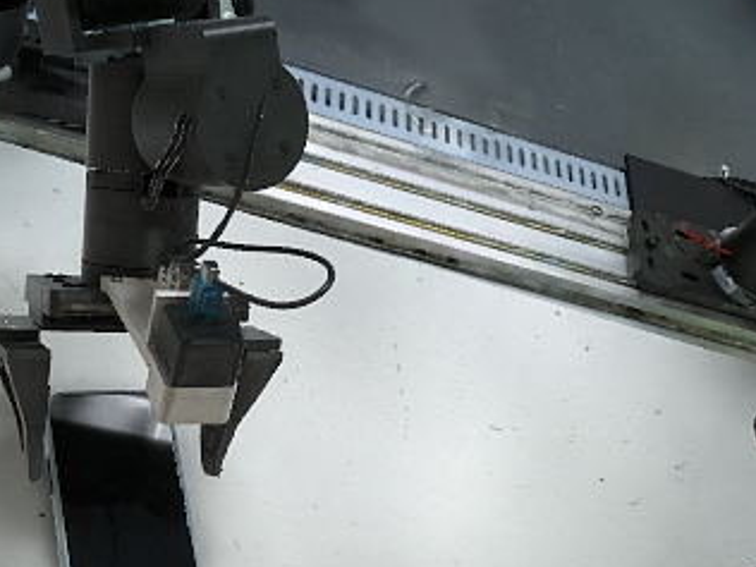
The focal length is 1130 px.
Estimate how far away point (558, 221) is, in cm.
86.9
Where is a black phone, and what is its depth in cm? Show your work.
Location: (125, 450)
Endpoints: (64, 524), (186, 508)
Span in the image = sqrt((186 - 64)^2 + (524 - 508)^2) = 123 px
Real span: about 6.9 cm
Distance = focal length * real span / span in the image = 1130 * 6.9 / 123 = 63.4 cm
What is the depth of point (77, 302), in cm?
53.0
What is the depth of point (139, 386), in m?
0.67
